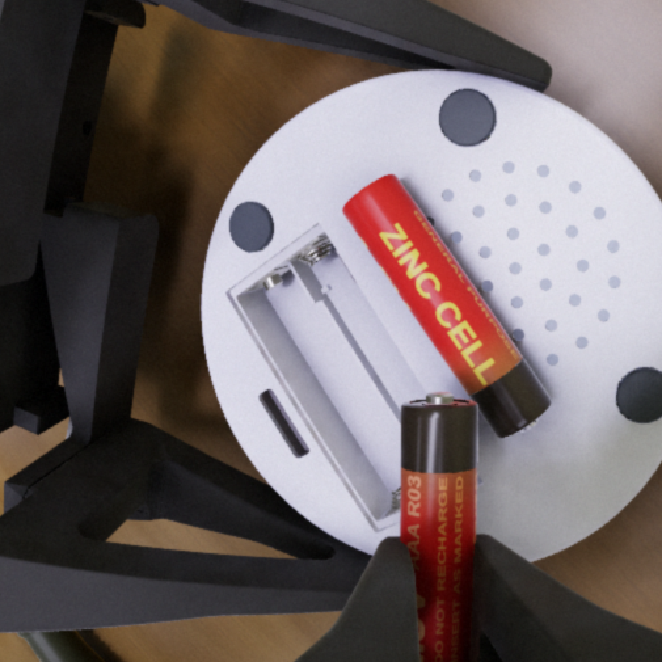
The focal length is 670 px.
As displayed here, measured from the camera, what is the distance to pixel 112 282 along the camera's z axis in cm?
13.6

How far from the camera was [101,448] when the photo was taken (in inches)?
5.70

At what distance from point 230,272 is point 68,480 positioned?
0.179 ft

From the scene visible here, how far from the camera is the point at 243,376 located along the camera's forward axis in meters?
0.127

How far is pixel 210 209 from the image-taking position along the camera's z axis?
169mm

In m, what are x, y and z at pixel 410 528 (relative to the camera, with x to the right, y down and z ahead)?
(0.010, 0.026, 0.085)

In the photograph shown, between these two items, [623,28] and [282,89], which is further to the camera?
[282,89]

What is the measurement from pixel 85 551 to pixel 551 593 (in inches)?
3.11

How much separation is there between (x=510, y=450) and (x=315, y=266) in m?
0.050

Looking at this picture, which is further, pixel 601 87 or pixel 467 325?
pixel 601 87

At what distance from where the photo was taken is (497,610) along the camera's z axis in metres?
0.070

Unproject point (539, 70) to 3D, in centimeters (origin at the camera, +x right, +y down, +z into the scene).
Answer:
(3.0, -3.7, 8.9)

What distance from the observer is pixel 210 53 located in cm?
16.0

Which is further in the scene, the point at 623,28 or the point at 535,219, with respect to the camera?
the point at 623,28

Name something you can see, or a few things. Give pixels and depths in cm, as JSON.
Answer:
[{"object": "red battery", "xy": [409, 245], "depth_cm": 9.7}]

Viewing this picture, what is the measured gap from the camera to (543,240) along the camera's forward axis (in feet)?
0.324

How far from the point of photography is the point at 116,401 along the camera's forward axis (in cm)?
15.4

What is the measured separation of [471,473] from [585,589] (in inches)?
3.71
